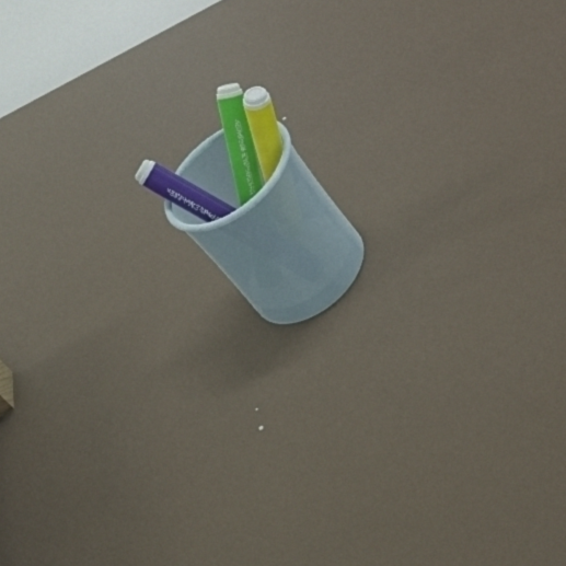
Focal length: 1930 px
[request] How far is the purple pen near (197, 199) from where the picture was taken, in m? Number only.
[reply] 1.20
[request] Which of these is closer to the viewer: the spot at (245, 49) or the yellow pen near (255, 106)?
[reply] yellow pen near (255, 106)
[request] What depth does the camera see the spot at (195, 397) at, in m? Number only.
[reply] 1.24
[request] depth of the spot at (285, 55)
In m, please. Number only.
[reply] 1.45
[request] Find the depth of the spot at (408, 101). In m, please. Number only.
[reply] 1.32
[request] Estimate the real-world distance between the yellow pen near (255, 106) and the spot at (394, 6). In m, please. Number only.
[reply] 0.28
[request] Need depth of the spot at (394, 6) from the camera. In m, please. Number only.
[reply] 1.41
